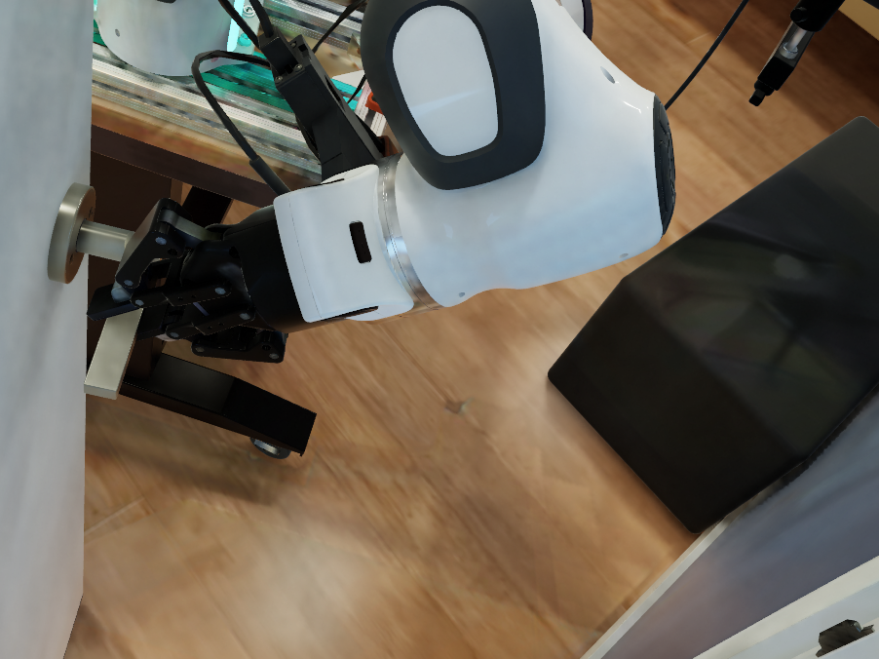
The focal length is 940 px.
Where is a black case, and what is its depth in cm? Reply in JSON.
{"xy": [836, 312], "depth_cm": 163.4}
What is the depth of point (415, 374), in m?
1.746
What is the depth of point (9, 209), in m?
0.472
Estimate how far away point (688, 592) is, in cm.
129.8
